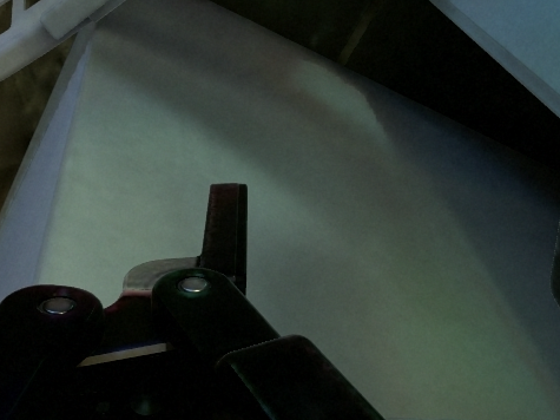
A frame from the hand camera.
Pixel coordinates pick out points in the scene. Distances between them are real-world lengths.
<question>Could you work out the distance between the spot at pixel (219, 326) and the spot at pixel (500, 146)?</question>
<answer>around 92.0 cm</answer>
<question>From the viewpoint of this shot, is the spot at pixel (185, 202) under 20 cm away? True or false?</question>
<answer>false</answer>
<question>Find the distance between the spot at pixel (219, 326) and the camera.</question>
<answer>around 11.4 cm</answer>
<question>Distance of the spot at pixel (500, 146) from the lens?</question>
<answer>around 99.3 cm</answer>
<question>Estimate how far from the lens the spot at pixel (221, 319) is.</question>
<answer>around 11.5 cm</answer>
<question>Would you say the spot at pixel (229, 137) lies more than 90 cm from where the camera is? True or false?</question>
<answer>false</answer>
